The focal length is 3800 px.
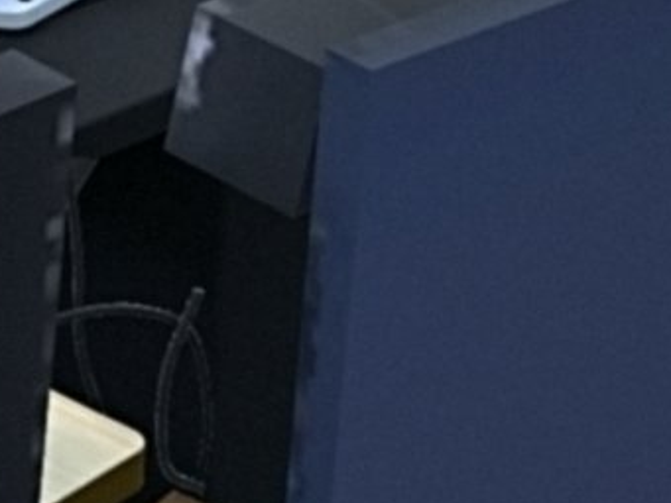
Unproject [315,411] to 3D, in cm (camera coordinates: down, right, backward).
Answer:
(5.3, -0.7, -126.3)

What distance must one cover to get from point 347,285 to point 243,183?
0.158ft

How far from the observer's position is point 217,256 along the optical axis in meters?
2.19

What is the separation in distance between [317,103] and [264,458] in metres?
1.10

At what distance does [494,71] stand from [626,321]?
15.9 cm

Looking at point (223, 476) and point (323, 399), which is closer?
point (323, 399)

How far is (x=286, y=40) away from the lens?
1228 millimetres

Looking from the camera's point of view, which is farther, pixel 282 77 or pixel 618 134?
pixel 618 134

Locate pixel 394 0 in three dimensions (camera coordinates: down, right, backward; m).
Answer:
(-0.083, 0.020, -1.259)

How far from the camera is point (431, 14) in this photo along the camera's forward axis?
1.24 metres

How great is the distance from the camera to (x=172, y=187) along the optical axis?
219.5 centimetres

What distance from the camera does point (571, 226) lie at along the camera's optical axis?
1.31 metres

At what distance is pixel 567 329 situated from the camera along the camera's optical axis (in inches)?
52.73

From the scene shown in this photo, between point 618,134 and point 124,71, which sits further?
point 124,71

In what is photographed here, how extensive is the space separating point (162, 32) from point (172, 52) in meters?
0.02

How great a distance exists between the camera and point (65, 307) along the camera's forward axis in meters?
2.30

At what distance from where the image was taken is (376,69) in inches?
47.02
